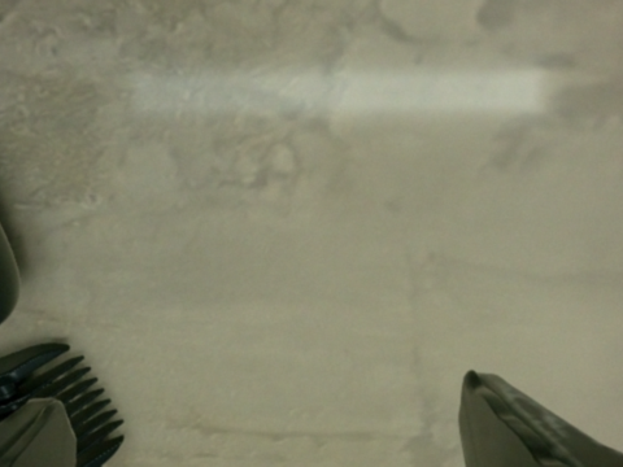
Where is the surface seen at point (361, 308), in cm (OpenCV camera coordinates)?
(1.6, 2.5, 29.7)

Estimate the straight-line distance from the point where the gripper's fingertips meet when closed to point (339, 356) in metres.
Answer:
0.17

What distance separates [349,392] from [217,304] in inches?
2.28

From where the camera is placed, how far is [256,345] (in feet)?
0.99

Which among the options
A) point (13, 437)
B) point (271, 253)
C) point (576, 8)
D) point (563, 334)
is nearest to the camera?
point (13, 437)

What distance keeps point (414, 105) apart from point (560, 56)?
4.4cm

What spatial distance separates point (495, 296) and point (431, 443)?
0.208 ft

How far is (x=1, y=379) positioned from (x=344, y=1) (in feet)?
0.52

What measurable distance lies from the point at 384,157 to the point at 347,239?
0.097 feet

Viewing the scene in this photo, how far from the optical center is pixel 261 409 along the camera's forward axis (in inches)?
12.31

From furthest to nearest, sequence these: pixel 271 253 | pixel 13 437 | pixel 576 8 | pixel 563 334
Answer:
1. pixel 563 334
2. pixel 271 253
3. pixel 576 8
4. pixel 13 437

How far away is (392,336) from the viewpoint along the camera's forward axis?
0.30m

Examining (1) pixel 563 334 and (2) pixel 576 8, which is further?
(1) pixel 563 334

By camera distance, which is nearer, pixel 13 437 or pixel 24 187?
pixel 13 437

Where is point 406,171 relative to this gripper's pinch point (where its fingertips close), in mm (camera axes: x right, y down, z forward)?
(37, -42, 137)

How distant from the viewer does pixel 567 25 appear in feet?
0.85

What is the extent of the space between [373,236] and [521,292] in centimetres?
5.5

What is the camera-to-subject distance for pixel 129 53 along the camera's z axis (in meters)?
0.25

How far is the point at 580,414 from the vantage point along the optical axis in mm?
324

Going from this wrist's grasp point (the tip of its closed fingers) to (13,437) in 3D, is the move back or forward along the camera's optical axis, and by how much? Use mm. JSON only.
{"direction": "back", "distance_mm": 20}

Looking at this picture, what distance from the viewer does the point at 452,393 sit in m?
0.32

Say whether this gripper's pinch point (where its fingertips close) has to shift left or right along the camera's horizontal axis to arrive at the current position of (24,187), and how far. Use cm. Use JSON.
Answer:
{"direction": "left", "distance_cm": 7.8}

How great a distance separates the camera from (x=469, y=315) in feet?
0.99

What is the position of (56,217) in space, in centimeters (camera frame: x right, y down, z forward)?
(-7.8, -0.5, 27.4)

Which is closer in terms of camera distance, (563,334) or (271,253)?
(271,253)

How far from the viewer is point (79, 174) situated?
0.27 metres

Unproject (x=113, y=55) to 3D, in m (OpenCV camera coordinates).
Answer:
(-0.056, -0.050, 0.253)
